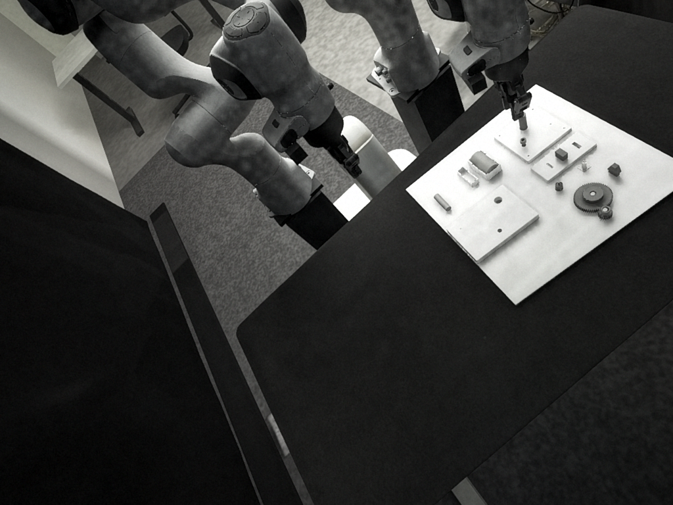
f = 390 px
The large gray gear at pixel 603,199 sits 0.727 m from the camera.
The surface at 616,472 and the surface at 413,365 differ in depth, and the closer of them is the surface at 413,365.
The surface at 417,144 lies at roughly 1.367 m from the camera.
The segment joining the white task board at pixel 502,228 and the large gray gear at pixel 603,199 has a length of 0.179 m.
